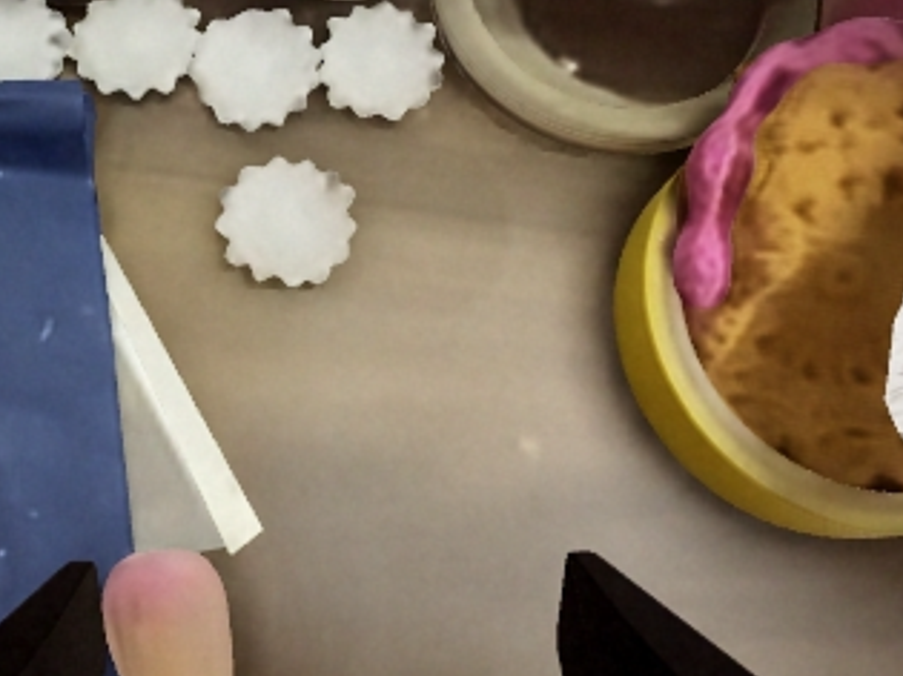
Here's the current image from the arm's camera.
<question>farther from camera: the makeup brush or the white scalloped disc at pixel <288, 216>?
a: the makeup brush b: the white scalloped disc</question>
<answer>b</answer>
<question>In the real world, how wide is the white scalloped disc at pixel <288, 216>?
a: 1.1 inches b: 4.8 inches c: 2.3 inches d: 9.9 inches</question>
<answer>a</answer>
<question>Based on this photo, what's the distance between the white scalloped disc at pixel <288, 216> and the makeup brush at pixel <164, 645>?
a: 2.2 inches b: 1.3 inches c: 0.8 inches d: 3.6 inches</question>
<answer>d</answer>
